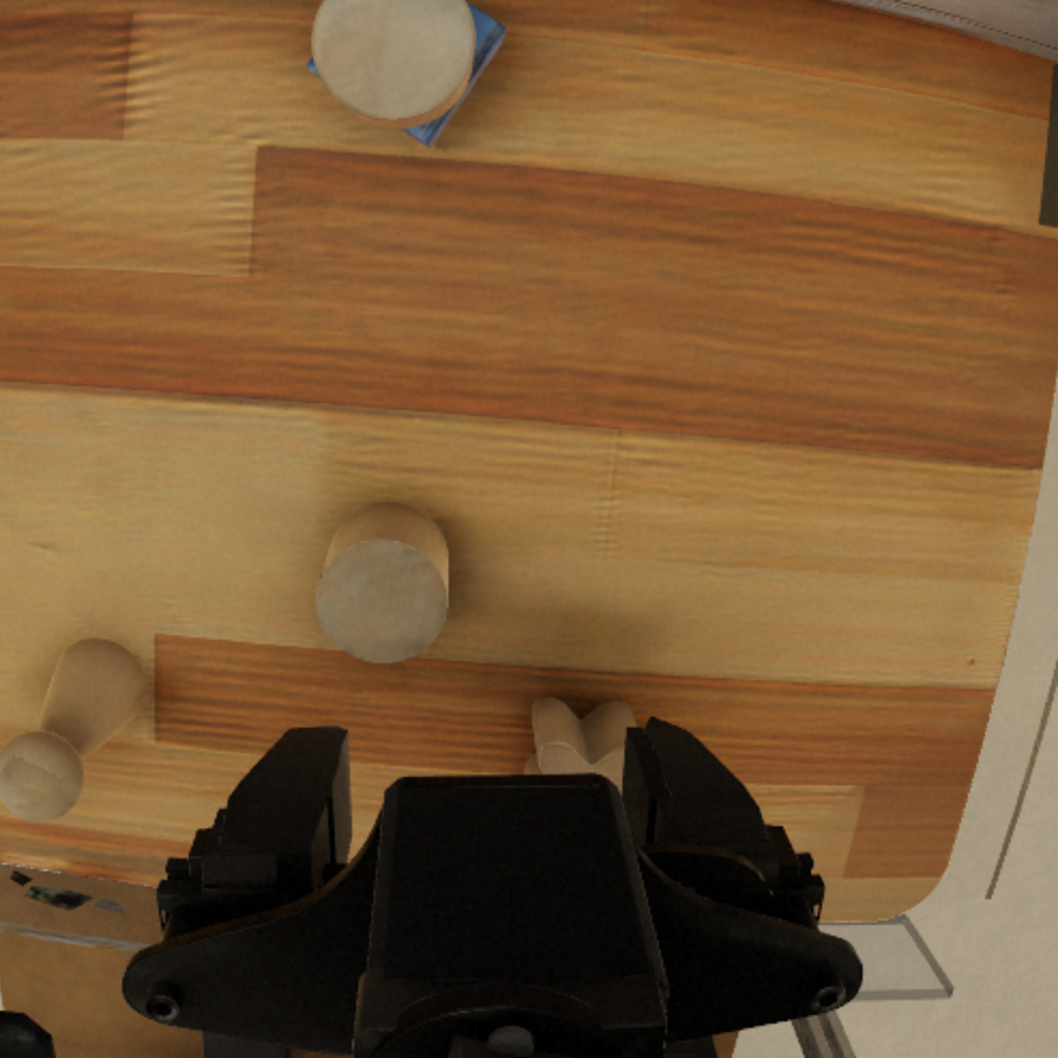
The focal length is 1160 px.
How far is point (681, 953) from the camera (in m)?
0.143
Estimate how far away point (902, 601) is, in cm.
28.0
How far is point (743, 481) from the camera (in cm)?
27.2
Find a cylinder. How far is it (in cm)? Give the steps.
Position in the image: (376, 65)
Opposite edges: (311, 45), (475, 45)
Size in pixels = 475 - 311 = 164 px
Physical size ≈ 2.9 cm
Distance = focal length · physical size / size in pixels = 1160 · 2.9 / 164 = 20.5 cm
